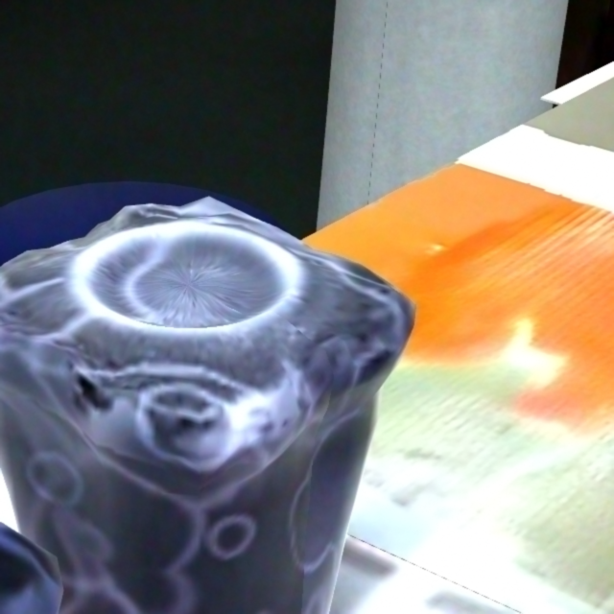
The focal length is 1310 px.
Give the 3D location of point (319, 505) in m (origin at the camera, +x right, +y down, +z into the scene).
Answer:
(0.003, 0.044, 0.290)

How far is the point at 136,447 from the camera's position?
24.9cm

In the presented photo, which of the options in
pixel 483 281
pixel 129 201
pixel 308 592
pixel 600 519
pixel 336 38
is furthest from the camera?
pixel 129 201

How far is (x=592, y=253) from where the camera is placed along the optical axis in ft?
1.739

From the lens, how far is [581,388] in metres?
0.444

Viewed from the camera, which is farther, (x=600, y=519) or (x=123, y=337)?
(x=600, y=519)

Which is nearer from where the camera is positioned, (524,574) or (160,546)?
(160,546)

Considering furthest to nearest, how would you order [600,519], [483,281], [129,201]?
1. [129,201]
2. [483,281]
3. [600,519]

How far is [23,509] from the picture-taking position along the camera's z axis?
291mm

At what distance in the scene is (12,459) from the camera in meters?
0.285

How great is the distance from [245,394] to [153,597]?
54 millimetres

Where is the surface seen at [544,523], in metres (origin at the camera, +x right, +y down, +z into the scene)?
(0.069, 0.063, 0.381)

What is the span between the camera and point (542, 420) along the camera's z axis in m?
0.426

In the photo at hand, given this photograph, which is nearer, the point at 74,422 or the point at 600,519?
the point at 74,422

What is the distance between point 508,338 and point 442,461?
0.081m

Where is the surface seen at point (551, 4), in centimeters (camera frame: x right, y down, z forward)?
(16.3, -20.2, 87.7)

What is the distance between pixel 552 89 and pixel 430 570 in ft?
2.056

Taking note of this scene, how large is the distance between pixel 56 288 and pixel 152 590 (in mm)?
66

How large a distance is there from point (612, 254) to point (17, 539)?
36.5 cm

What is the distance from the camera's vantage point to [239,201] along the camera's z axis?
1.248 metres

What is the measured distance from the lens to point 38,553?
8.35 inches

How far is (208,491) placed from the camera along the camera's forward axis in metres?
0.256

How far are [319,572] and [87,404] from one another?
79 mm
